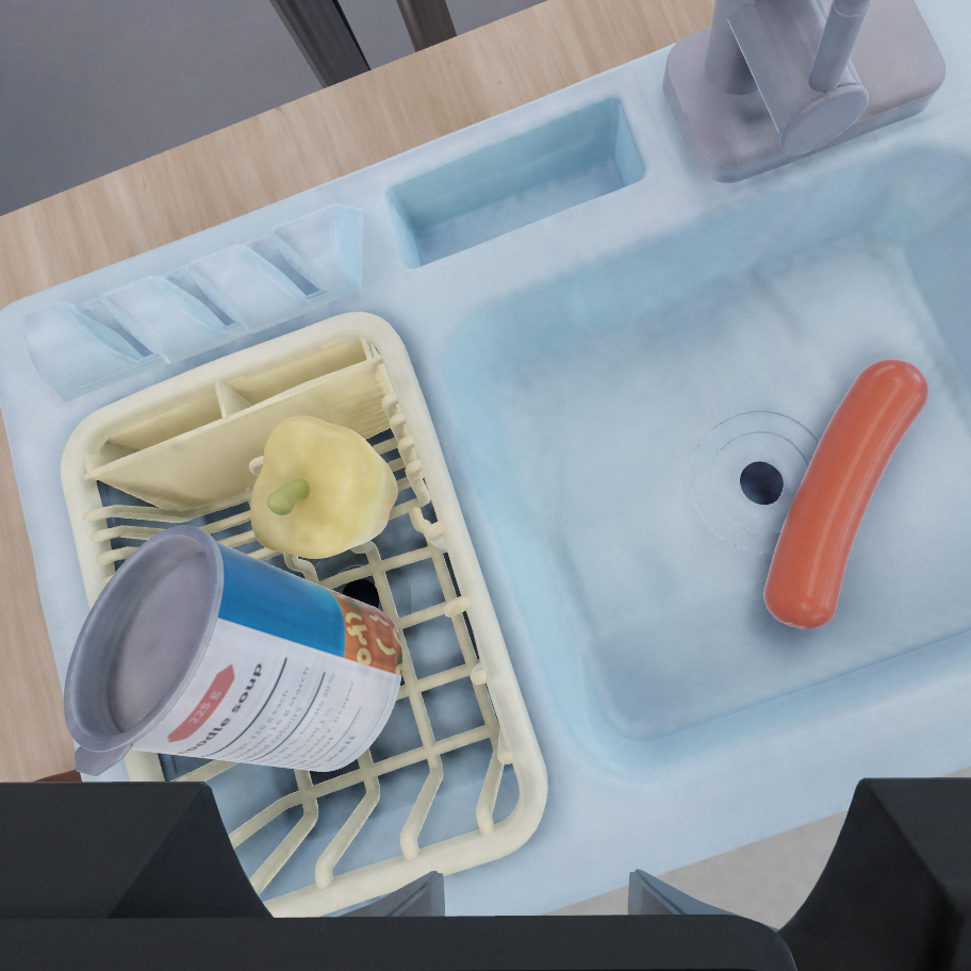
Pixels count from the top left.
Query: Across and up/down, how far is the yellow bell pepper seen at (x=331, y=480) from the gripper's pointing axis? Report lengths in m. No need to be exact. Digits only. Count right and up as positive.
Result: -0.06, 0.06
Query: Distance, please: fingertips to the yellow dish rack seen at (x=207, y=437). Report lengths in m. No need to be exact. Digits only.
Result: 0.18
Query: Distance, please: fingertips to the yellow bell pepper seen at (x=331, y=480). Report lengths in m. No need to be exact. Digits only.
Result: 0.13
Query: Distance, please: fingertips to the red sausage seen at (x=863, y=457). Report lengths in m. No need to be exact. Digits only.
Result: 0.18
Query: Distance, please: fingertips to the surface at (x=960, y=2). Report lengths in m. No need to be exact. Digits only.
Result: 0.31
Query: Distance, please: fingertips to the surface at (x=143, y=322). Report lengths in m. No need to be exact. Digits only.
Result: 0.21
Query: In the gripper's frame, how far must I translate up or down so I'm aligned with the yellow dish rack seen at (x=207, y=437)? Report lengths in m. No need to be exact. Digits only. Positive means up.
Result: 0.07
